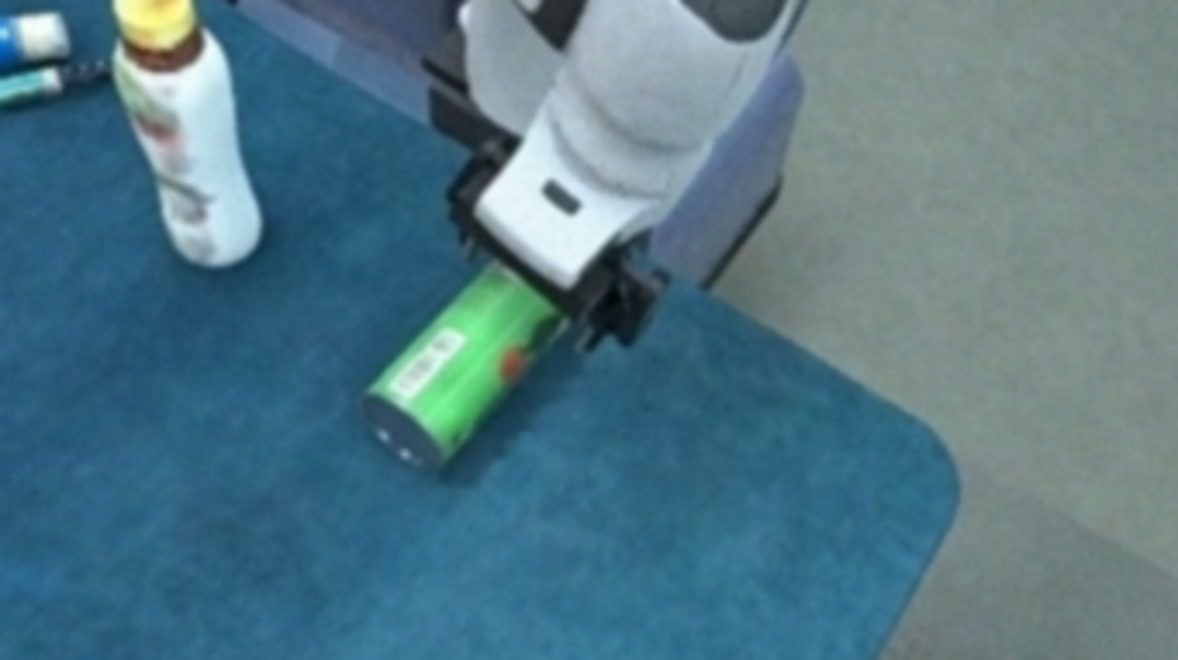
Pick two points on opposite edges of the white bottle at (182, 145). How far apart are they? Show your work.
True span ≈ 5.5 cm
Edges: (148, 157), (234, 128)
Apparent span = sqrt((234 - 148)^2 + (157 - 128)^2) = 91 px
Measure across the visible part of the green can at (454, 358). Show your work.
True span ≈ 6.3 cm
Edges: (426, 331), (498, 400)
Apparent span = sqrt((498 - 426)^2 + (400 - 331)^2) = 100 px
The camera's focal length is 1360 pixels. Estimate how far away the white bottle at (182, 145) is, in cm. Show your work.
Distance from the camera = focal length * true span / apparent span = 1360 * 5.5 / 91 = 82.2 cm
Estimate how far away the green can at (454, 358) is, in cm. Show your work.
Distance from the camera = focal length * true span / apparent span = 1360 * 6.3 / 100 = 85.7 cm
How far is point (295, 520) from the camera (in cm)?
86.2
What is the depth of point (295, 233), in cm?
96.4
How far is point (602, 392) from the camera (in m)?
0.94
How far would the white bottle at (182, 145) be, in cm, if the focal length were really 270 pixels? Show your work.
Distance from the camera = focal length * true span / apparent span = 270 * 5.5 / 91 = 16.3 cm
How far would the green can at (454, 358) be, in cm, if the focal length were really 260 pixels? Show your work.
Distance from the camera = focal length * true span / apparent span = 260 * 6.3 / 100 = 16.4 cm
